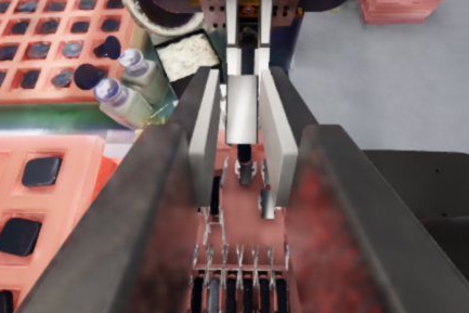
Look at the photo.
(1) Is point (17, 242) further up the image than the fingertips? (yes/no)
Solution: No.
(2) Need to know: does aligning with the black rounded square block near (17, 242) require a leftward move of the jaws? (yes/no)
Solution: yes
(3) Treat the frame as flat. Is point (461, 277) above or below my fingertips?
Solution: In the frame, point (461, 277) is below the fingertips.
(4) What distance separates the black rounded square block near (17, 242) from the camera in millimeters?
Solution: The distance from the camera to the black rounded square block near (17, 242) is 234 millimetres.
